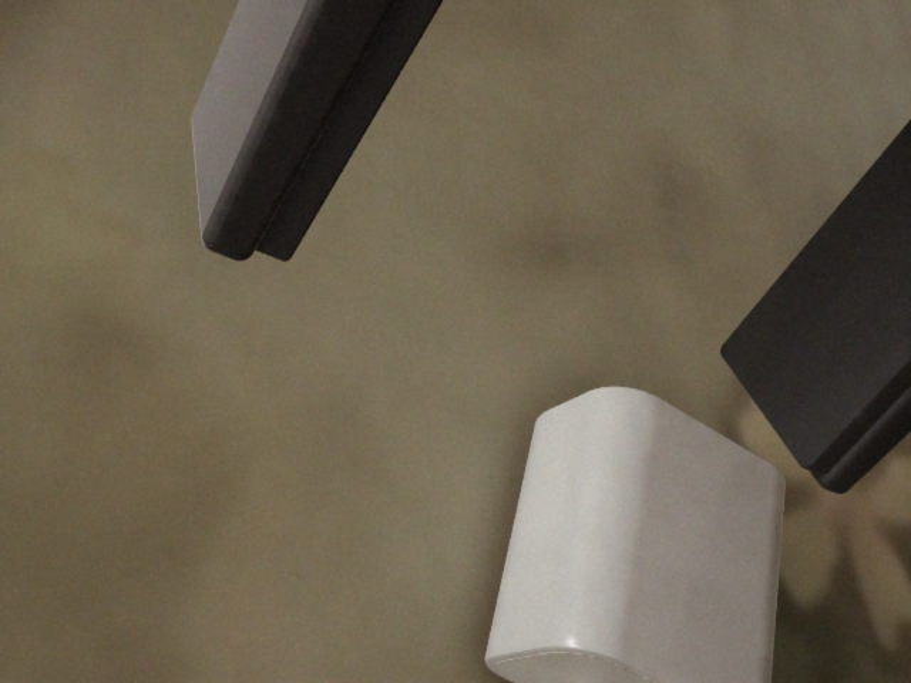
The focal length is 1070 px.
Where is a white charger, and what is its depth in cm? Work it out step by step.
Pixel: (652, 514)
Edge pixels: (512, 530), (781, 550)
Size in pixels = √((781 - 512)² + (550 - 530)²) = 270 px
Physical size ≈ 4.3 cm
Depth = focal length × physical size / size in pixels = 1070 × 4.3 / 270 = 17.0 cm
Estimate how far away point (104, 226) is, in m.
0.15
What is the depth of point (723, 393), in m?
0.22
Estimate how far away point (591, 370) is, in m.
0.20
